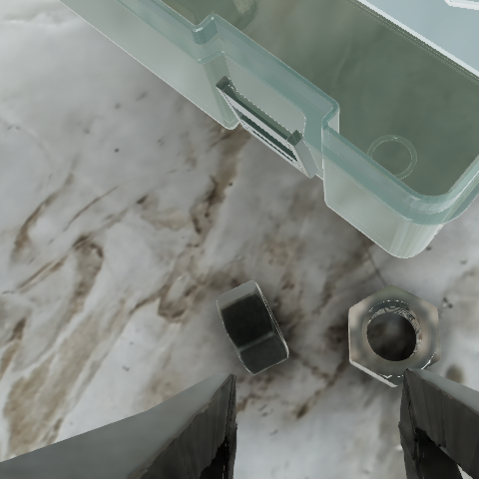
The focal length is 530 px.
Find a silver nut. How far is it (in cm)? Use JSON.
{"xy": [427, 340], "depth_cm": 13.8}
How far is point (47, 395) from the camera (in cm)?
15.4
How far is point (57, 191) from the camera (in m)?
0.17
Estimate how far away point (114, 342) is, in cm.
15.8
